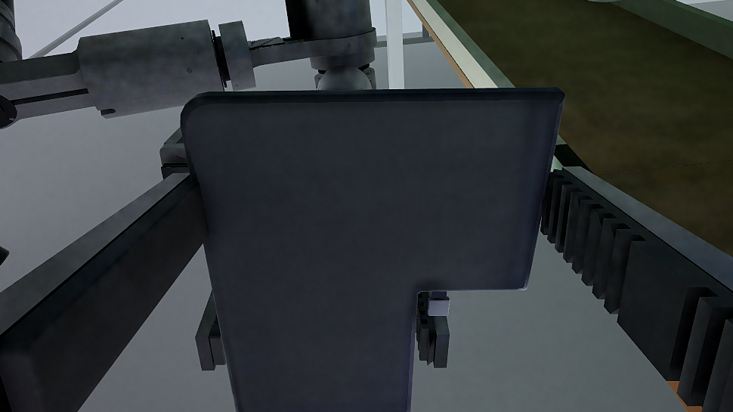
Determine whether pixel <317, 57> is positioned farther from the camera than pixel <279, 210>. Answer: yes
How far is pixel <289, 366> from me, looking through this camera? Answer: It's about 11.7 centimetres away.
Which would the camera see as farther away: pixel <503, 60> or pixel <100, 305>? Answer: It would be pixel <503, 60>.
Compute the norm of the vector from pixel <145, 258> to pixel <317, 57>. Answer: ~35.0 centimetres
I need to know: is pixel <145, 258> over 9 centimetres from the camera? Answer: no
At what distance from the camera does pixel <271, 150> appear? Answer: Roughly 9.0 centimetres.
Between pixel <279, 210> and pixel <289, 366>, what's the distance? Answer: Somewhere around 4.2 centimetres.
